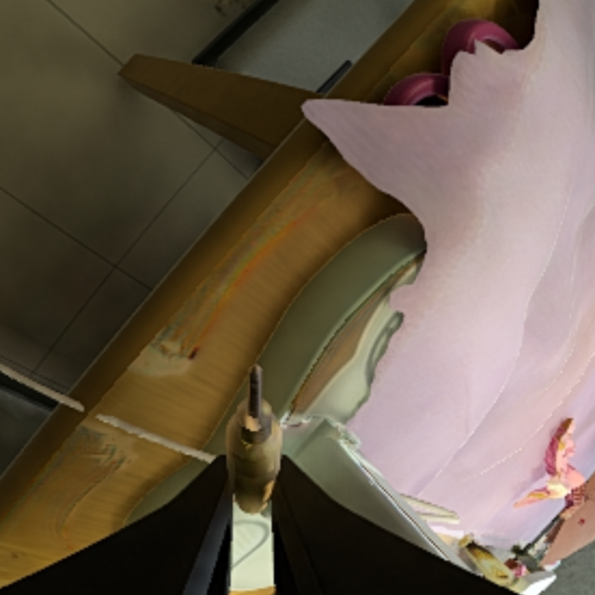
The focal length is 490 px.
- What is the distance between the camera and the grey extension table at pixel [520, 583], in mm?
- About 372 mm from the camera.
- Estimate how far the spot at pixel [130, 169] lies from the lilac fabric at pixel [507, 294] in the physical scene. (in mm)
- The distance is about 796 mm.
- From this vantage point, how far off is the awl at pixel [264, 443], in mm?
- Estimated at 68 mm.
- Do you think the spot at pixel [130, 169] or the lilac fabric at pixel [507, 294] is closer to the camera?
- Pretty sure it's the lilac fabric at pixel [507, 294].
- For the spot at pixel [438, 488] and the spot at pixel [417, 26], whose distance to the camera is larger?
- Looks like the spot at pixel [438, 488].
- Who's closer to the camera, the spot at pixel [514, 208] or the spot at pixel [462, 402]?
- Should be the spot at pixel [514, 208].
- i need the depth for the spot at pixel [458, 440]
(in mm)
- Around 218 mm.
- Depth to the spot at pixel [449, 466], please. (in mm)
- 293 mm, roughly.
